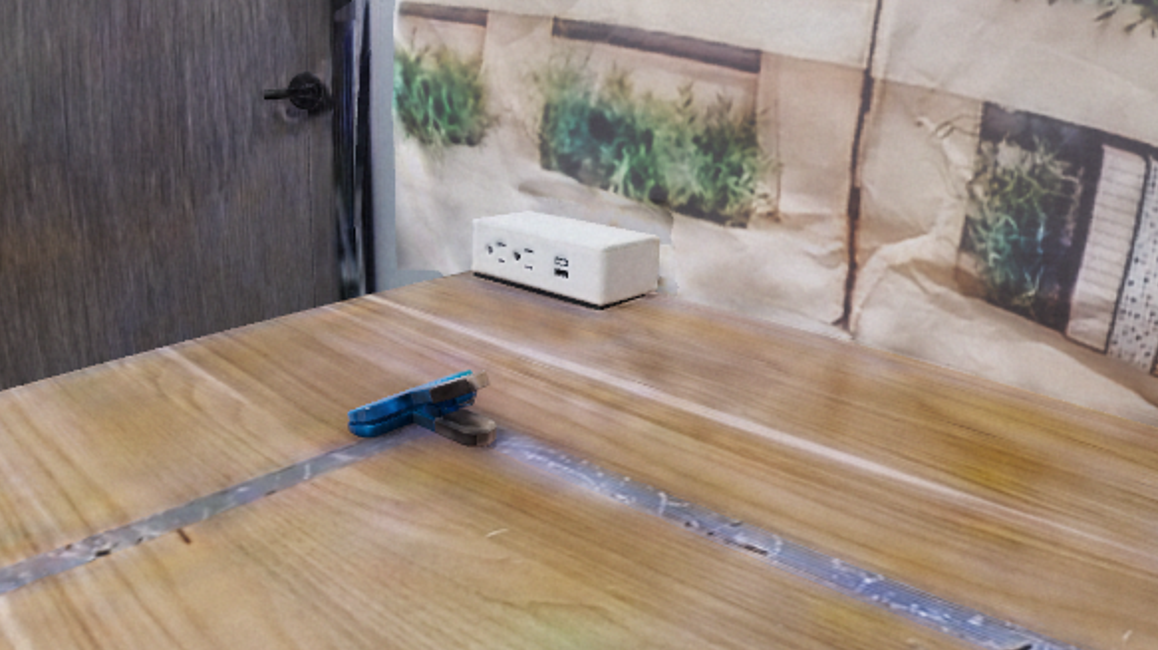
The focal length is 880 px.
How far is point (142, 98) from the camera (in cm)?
168.4
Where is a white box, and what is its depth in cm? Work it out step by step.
Pixel: (539, 249)
Opposite edges: (473, 242), (657, 278)
Size in the image = √((657 - 473)² + (278 - 242)²) = 187 px
True size ≈ 15.2 cm
Distance = focal length × true size / size in the image = 880 × 15.2 / 187 = 71.5 cm
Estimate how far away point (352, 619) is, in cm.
29.4
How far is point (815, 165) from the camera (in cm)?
54.7
